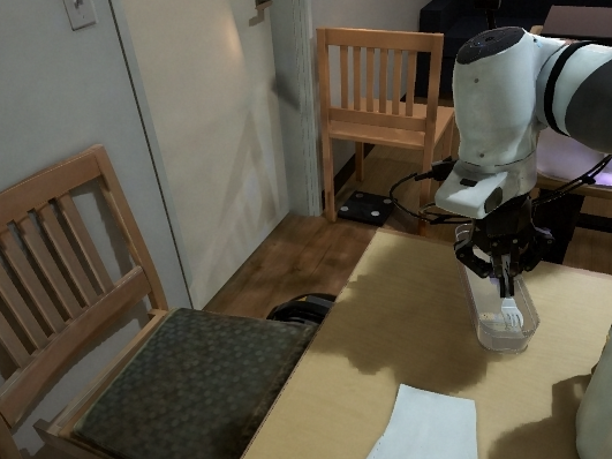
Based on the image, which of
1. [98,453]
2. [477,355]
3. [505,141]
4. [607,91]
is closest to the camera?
[607,91]

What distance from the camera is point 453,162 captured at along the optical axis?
680 millimetres

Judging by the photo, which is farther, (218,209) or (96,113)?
(218,209)

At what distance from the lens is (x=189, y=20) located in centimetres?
152.5

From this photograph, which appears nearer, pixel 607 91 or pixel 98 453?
pixel 607 91

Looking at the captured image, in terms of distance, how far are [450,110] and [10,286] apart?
1843 millimetres

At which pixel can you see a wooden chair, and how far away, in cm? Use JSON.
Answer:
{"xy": [362, 115], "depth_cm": 199.5}

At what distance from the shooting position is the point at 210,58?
64.95 inches

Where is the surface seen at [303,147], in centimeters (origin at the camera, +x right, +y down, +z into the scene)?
(-0.9, -36.0, 219.3)

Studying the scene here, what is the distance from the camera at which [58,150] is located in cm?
104.3

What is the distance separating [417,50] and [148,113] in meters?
1.001

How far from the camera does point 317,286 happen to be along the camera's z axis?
198.1 cm

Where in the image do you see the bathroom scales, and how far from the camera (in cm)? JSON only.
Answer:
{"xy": [354, 205], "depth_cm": 240.6}

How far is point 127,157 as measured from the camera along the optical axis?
1.219 m

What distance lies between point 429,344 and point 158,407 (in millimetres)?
579

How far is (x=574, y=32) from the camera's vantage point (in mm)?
1502

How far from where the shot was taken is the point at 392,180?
263.2 cm

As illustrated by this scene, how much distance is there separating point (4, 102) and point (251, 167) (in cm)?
115.0

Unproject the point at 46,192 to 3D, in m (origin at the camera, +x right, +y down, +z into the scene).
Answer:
(-0.520, -0.075, 1.021)
